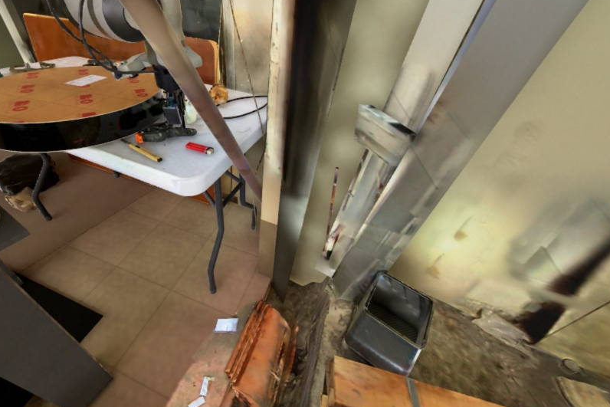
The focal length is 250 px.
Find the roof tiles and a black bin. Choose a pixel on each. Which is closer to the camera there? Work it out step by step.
Roof tiles: pixel (270, 336), depth ~ 92.7 cm
Black bin: pixel (384, 314), depth ~ 79.4 cm
Depths: 79.4 < 92.7
Answer: black bin
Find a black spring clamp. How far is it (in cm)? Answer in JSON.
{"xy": [161, 134], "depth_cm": 66.5}
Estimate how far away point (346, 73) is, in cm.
63.0
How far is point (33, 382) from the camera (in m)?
0.580
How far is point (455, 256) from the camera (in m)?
0.745
